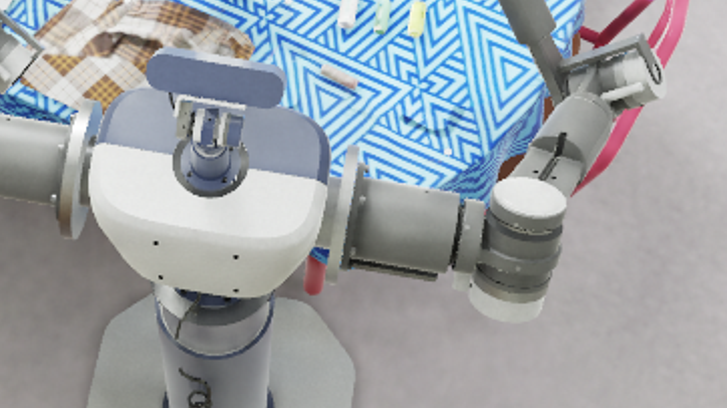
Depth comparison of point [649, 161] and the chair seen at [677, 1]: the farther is point [649, 161].
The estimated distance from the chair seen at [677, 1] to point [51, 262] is 1.39 m.
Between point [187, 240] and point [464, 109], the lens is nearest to point [187, 240].
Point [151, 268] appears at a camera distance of 2.25 m.
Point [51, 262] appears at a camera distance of 3.50 m.
